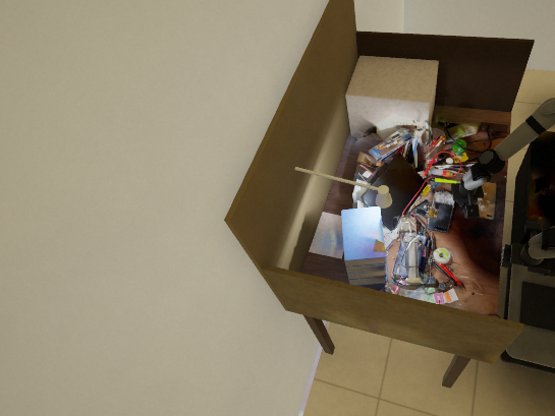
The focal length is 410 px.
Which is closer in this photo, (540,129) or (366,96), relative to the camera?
(540,129)

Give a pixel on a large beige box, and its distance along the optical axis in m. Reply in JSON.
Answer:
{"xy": [406, 88], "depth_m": 1.504}

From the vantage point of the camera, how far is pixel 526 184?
1.879m

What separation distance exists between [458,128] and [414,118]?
0.235 meters

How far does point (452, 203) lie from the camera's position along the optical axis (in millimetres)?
1459

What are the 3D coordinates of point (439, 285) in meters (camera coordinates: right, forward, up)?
(0.550, 1.305, -0.258)

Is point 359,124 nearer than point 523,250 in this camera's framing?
No

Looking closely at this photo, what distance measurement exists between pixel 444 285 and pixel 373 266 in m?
0.264

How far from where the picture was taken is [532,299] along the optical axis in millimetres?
1684

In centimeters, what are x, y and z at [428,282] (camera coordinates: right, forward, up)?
(51.4, 131.4, -24.9)

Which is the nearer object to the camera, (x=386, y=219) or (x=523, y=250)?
(x=523, y=250)

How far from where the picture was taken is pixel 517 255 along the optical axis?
1062 mm

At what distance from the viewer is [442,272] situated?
4.351 feet

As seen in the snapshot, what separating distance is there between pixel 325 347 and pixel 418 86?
1.215 meters

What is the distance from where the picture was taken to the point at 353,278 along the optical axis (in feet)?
4.402

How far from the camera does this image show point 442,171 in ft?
5.005

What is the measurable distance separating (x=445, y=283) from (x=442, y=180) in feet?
1.381

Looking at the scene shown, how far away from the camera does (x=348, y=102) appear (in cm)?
159.2
